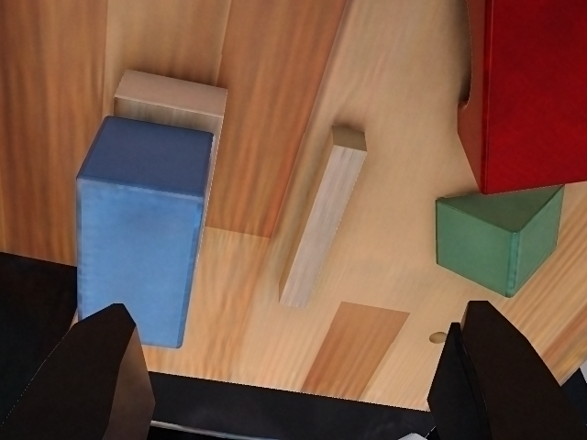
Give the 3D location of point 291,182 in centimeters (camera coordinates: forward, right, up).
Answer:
(18.9, -0.1, 1.2)

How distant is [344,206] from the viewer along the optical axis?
7.15 inches

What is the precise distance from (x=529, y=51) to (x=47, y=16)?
0.386 feet

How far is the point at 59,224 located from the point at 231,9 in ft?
0.317

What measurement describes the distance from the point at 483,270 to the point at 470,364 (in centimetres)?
10.9

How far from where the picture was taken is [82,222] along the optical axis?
139 millimetres

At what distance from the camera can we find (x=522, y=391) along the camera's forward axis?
0.088 meters

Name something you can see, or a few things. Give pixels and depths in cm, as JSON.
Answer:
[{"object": "green triangular block", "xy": [470, 229], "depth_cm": 18.9}, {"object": "thin wooden stick", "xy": [319, 225], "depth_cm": 18.7}, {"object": "blue block", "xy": [148, 165], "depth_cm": 13.9}]

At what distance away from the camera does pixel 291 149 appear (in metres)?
0.181

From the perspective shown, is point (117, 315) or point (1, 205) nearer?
point (117, 315)

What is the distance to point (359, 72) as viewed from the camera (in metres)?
0.164

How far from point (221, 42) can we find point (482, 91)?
0.223 feet

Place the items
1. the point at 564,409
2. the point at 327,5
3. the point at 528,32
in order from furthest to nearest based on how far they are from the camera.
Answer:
the point at 327,5, the point at 528,32, the point at 564,409

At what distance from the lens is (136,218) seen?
0.139 metres

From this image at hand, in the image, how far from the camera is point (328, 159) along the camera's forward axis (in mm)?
170

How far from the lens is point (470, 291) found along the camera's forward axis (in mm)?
223

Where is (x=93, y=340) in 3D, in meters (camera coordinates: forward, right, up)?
(0.091, -0.031, -0.019)

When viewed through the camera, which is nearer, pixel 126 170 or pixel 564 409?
pixel 564 409
